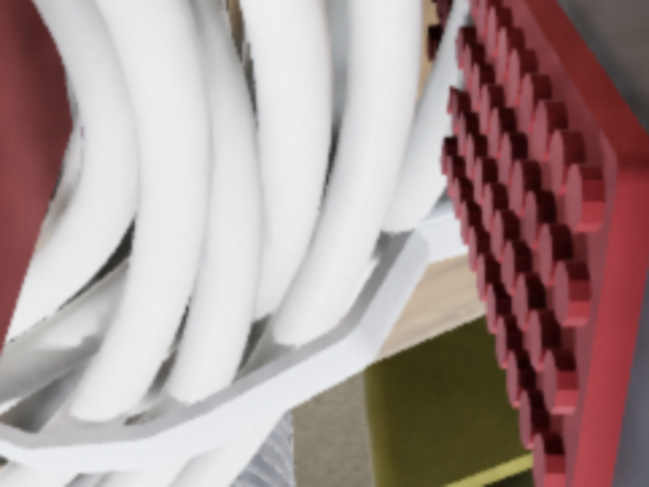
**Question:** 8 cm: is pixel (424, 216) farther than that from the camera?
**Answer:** yes

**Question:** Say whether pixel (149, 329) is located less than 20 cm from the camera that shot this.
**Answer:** yes

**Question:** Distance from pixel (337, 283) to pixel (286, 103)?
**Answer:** about 2.2 cm

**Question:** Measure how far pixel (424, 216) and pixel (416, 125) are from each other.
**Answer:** about 1.1 cm

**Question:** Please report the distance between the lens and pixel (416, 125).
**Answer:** about 10.1 cm

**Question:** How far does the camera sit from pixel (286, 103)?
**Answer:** about 8.5 cm

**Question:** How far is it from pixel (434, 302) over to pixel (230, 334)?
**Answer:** about 9.2 cm

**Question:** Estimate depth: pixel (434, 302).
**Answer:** about 19.1 cm

